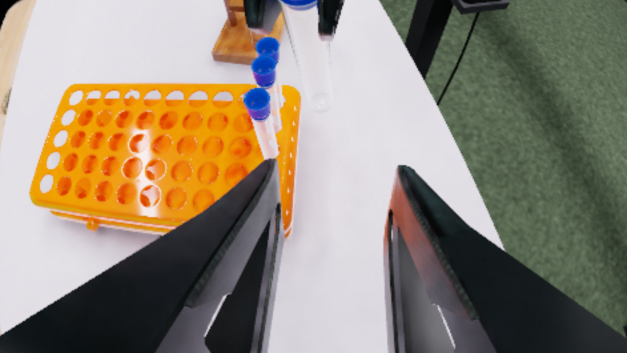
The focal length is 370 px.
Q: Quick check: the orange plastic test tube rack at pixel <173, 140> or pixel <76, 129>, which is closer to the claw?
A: the orange plastic test tube rack at pixel <173, 140>
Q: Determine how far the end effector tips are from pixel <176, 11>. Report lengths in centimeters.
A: around 40.1 centimeters
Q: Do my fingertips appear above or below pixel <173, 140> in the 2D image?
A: below
